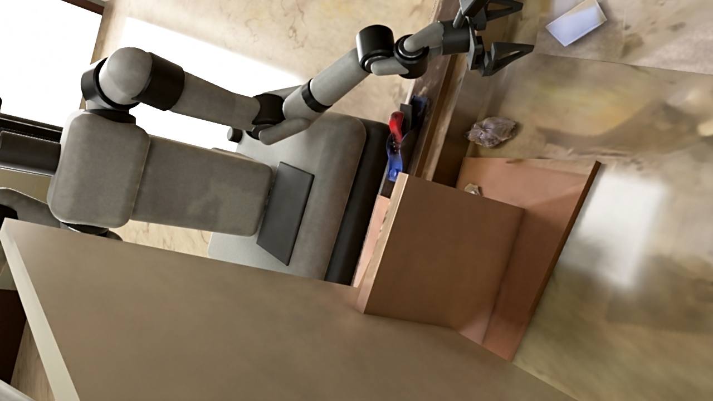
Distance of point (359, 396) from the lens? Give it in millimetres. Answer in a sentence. Point (359, 396) sits about 404mm away.
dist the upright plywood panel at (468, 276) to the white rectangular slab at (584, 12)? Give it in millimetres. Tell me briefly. Roughly 469mm.
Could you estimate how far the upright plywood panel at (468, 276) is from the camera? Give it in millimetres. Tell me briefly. Estimated at 810mm.
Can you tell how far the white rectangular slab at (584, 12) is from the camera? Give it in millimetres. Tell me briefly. Depth: 833mm.
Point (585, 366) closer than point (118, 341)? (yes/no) no
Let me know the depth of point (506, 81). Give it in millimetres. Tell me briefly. 958mm from the camera.
